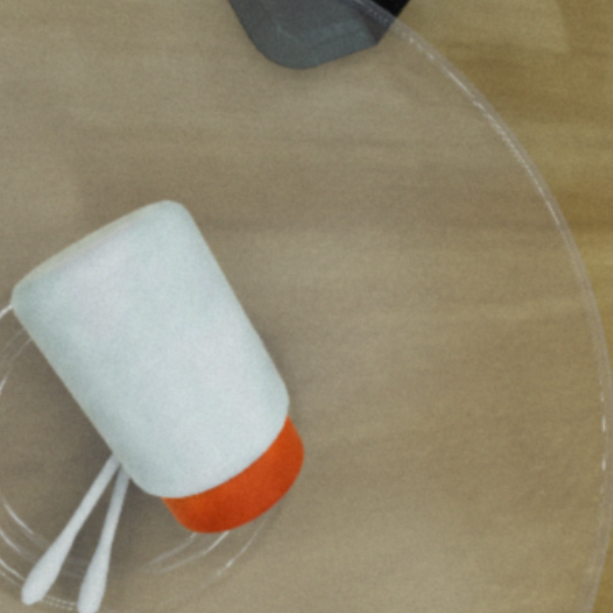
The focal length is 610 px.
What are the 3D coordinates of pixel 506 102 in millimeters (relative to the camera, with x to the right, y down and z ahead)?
(63, -64, 204)

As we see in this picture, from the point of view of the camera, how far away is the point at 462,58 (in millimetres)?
202

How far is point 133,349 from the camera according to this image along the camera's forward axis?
0.09 meters

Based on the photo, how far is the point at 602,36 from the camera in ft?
0.74

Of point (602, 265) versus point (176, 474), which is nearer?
point (176, 474)

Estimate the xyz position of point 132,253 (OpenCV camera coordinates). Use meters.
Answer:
(-0.026, -0.008, 0.090)

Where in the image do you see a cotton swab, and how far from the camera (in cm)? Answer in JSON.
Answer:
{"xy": [96, 594], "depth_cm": 11.5}

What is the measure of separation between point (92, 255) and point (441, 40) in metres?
0.15

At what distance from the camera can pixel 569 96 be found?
0.701ft

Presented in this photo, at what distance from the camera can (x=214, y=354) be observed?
0.10m

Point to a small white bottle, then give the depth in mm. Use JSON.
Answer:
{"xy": [160, 387], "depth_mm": 94}

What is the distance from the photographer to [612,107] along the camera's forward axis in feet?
0.72

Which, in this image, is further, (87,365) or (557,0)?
(557,0)

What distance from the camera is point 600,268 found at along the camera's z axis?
0.20 m

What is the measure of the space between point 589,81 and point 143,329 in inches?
7.54

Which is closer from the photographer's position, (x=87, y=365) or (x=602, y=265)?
(x=87, y=365)

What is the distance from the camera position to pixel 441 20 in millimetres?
203

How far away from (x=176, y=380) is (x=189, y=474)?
17 mm
